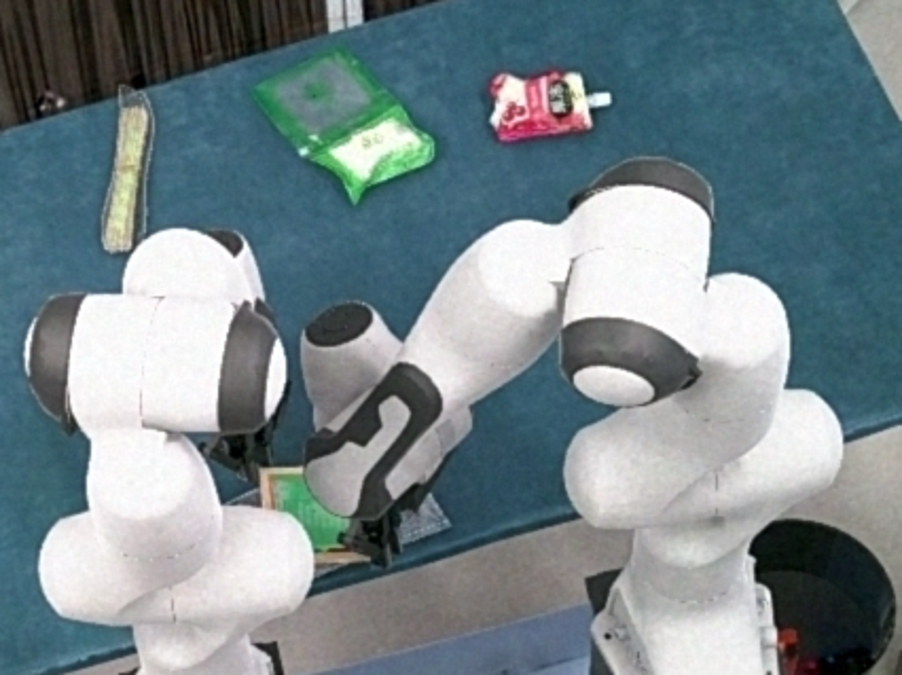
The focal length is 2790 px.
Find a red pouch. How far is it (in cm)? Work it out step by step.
Location: (536, 98)
Endpoints: (495, 108), (592, 99)
Apparent span = sqrt((592 - 495)^2 + (108 - 99)^2) = 97 px
Physical span ≈ 11.1 cm
Depth = focal length * physical span / apparent span = 2790 * 11.1 / 97 = 319.3 cm
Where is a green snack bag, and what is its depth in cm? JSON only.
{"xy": [333, 83], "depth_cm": 329.0}
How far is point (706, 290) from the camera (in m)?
2.339
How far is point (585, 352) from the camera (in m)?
2.280
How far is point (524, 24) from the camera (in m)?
3.306
